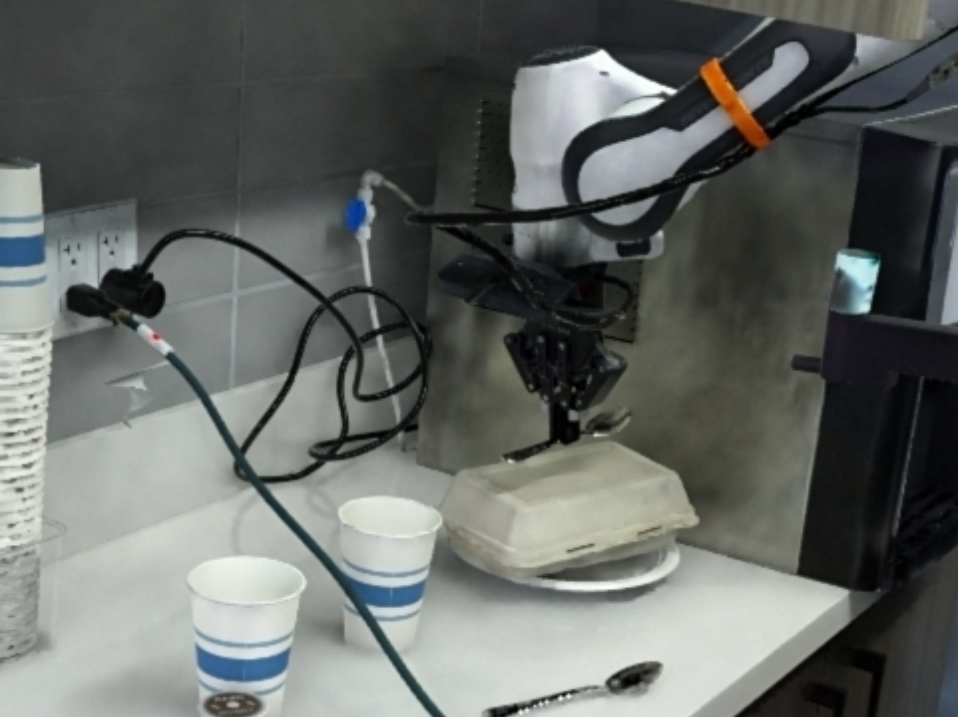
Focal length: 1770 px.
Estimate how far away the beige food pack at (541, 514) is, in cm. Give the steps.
Real size ~ 23.0 cm
Edge pixels: (448, 533), (683, 486)
Apparent size = sqrt((683 - 448)**2 + (533 - 486)**2) = 240 px
Depth = focal length * real size / apparent size = 1770 * 23.0 / 240 = 169.6 cm
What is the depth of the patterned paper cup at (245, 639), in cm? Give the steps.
Real size ~ 7.4 cm
Edge pixels: (193, 629), (290, 649)
Apparent size = sqrt((290 - 193)**2 + (649 - 629)**2) = 99 px
Depth = focal length * real size / apparent size = 1770 * 7.4 / 99 = 132.3 cm
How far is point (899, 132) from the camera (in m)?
1.60
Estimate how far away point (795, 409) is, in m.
1.71
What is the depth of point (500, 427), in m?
1.89
